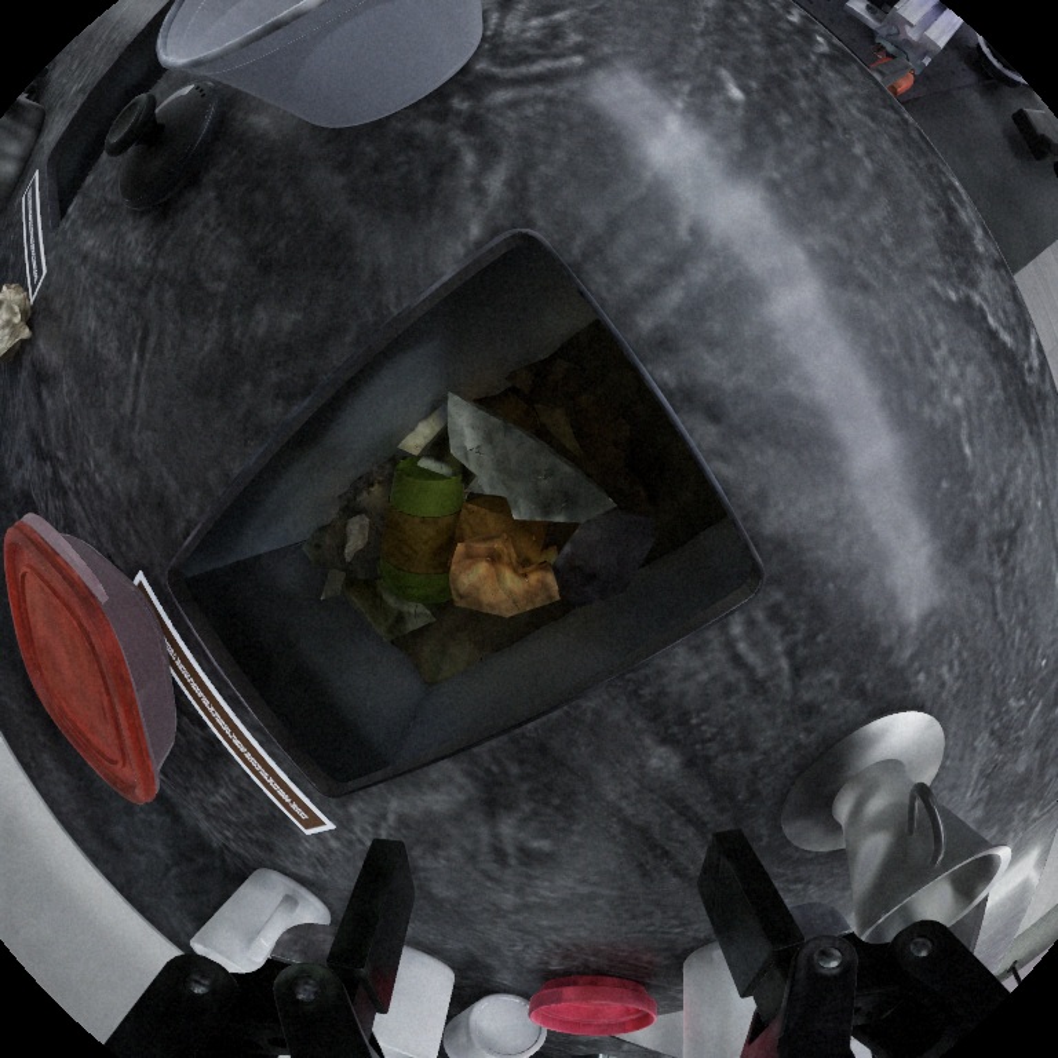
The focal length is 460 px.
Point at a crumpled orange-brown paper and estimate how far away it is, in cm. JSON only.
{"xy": [480, 564], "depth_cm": 34.7}
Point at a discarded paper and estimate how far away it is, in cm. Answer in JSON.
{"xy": [473, 429], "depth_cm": 31.3}
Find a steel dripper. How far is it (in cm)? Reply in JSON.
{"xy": [896, 805], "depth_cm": 11.8}
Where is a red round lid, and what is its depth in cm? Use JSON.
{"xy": [605, 1000], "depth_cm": 18.9}
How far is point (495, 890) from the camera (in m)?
0.201
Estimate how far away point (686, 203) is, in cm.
11.8
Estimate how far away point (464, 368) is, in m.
0.322
